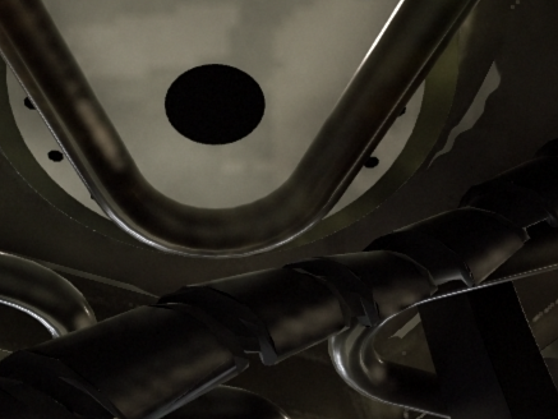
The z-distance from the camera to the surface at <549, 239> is ten centimetres.
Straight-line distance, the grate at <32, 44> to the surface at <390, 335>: seventeen centimetres.
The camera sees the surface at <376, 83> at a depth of eight centimetres.
